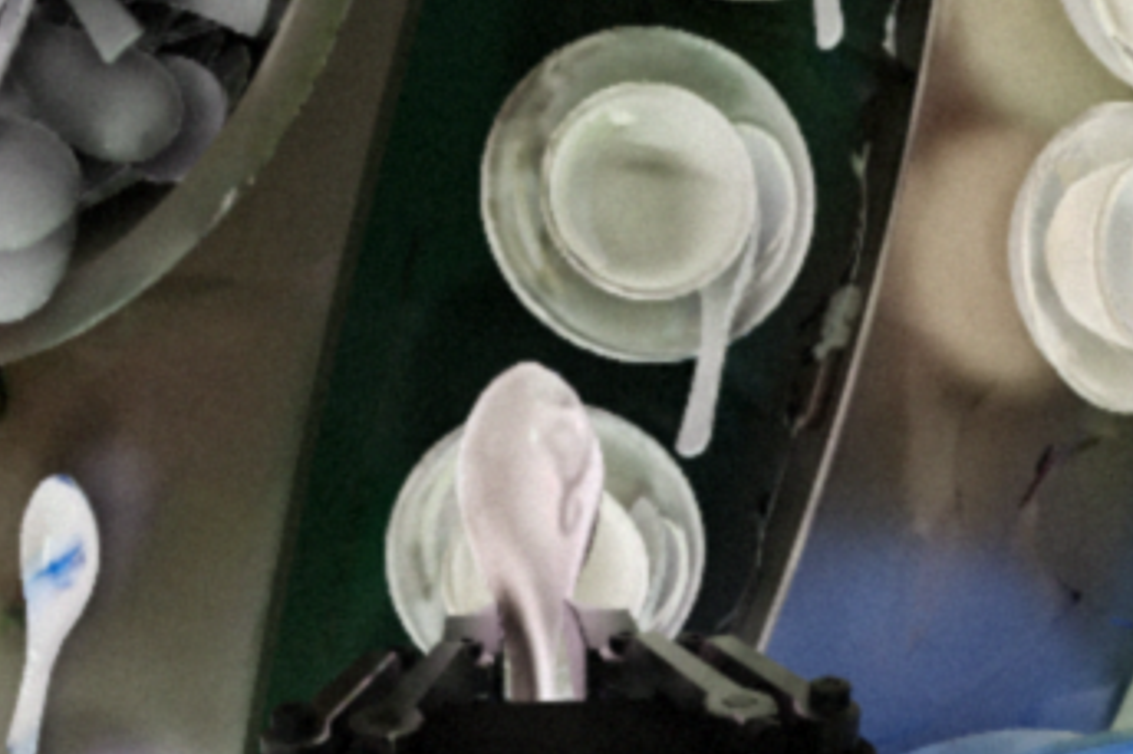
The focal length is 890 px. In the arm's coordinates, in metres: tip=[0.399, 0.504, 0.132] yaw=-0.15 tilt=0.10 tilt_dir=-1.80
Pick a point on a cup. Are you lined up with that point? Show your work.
Cup: pixel (666, 209)
Spot straight below the gripper: (518, 499)
Gap right in the image ≈ 0.059 m
Gap up in the image ≈ 0.110 m
Image right, in the arm's axes = (cos(yaw), sin(yaw)) = (cos(-0.15), sin(-0.15)) = (0.989, -0.149)
Image up, in the arm's axes = (-sin(yaw), cos(yaw)) = (0.149, 0.989)
Move = gap right × image right + gap up × image up = 0.059 × (0.989, -0.149) + 0.110 × (0.149, 0.989) = (0.075, 0.100) m
Goal = tip + move = (0.399, 0.504) + (0.075, 0.100) = (0.474, 0.604) m
Length of the move = √(0.075² + 0.100²) = 0.125 m
Lined up (within 0.02 m)? 0.125 ≥ 0.02, so no
